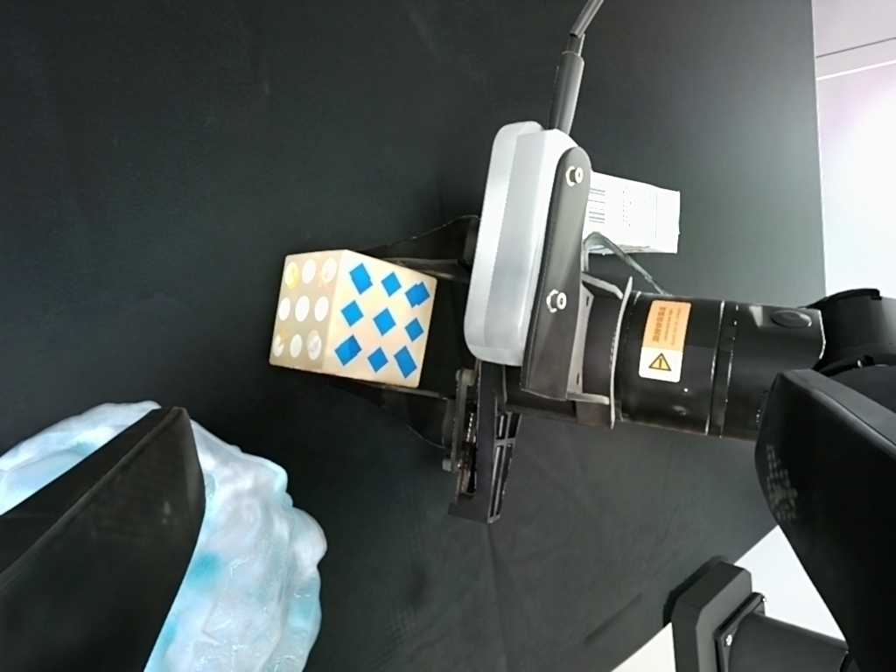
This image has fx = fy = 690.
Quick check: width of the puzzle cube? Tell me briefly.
About 7.6 centimeters across.
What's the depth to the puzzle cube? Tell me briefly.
It's about 31.4 centimeters away.
